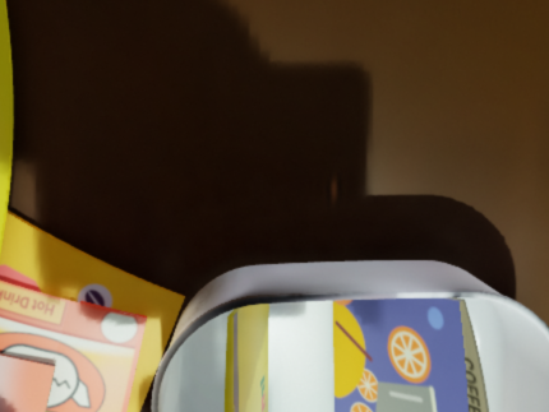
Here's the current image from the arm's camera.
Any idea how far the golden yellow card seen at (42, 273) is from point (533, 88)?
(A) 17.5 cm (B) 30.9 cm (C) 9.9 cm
A
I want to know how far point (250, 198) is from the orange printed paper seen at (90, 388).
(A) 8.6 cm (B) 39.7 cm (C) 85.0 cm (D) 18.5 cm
A
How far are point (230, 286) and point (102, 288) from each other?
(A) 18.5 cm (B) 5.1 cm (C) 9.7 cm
B
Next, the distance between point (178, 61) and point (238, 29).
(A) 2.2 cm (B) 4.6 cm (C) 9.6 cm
A
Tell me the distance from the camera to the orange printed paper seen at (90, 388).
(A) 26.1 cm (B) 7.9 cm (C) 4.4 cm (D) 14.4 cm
A
